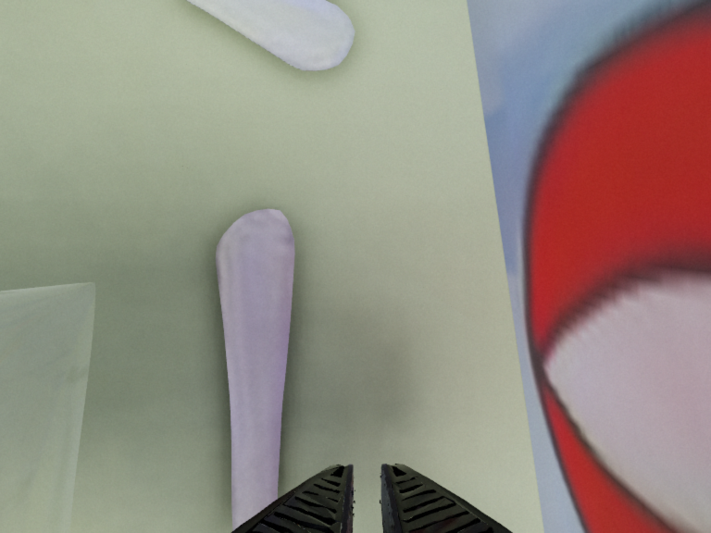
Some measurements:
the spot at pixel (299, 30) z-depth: 5.9 inches
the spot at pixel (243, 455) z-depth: 6.1 inches
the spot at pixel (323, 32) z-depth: 5.9 inches
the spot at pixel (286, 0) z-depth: 5.8 inches
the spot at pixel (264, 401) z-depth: 6.2 inches
